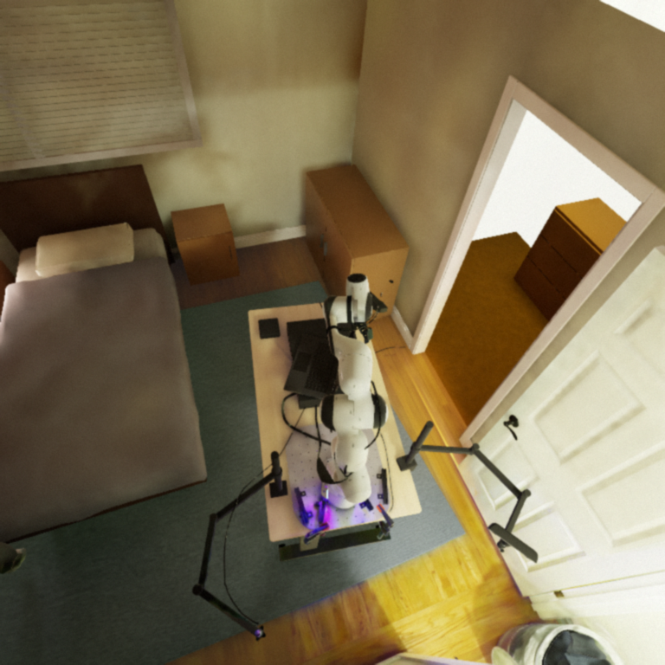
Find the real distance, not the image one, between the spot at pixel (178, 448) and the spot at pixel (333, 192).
Approx. 2.24 m.
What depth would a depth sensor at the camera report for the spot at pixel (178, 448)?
Approx. 2.31 m.
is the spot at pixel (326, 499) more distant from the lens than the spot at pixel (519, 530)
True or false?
False.
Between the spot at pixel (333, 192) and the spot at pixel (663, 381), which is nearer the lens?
The spot at pixel (663, 381).
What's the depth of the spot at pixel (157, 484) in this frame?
Approx. 2.28 m.
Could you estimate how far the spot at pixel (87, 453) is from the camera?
Approx. 2.26 m.
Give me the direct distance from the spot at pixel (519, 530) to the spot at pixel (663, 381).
Approx. 1.36 m.
